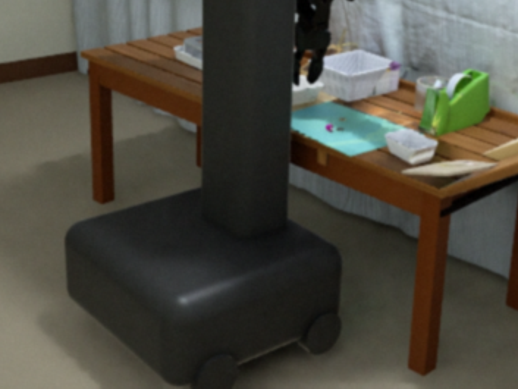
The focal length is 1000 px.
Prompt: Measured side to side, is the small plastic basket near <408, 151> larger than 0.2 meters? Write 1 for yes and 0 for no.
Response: 0

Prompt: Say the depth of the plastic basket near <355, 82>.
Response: 2.47 meters

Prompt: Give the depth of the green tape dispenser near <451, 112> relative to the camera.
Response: 2.31 meters

